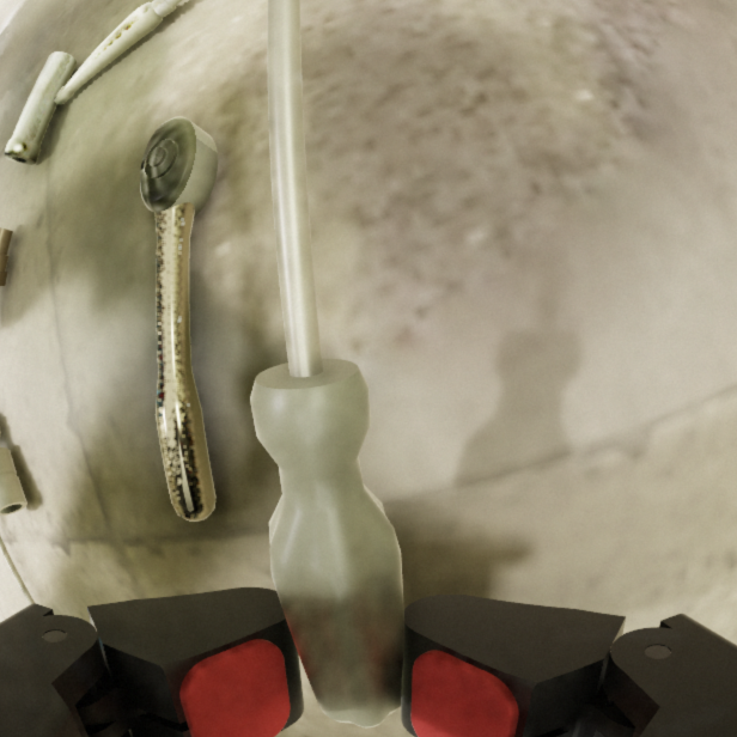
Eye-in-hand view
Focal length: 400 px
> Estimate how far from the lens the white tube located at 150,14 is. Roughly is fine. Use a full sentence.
The camera's distance to the white tube located at 150,14 comes out to 14 centimetres.
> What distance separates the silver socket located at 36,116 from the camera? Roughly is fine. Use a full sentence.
From the viewpoint of this photo, the silver socket located at 36,116 is 16 centimetres away.
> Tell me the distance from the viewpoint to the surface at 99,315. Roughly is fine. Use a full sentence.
The surface at 99,315 appears at a camera distance of 16 centimetres.
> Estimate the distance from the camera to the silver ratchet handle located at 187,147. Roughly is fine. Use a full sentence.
The distance from the camera to the silver ratchet handle located at 187,147 is 12 centimetres.
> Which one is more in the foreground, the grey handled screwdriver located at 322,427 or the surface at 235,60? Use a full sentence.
Of the grey handled screwdriver located at 322,427 and the surface at 235,60, the one in front from the camera's view is the grey handled screwdriver located at 322,427.
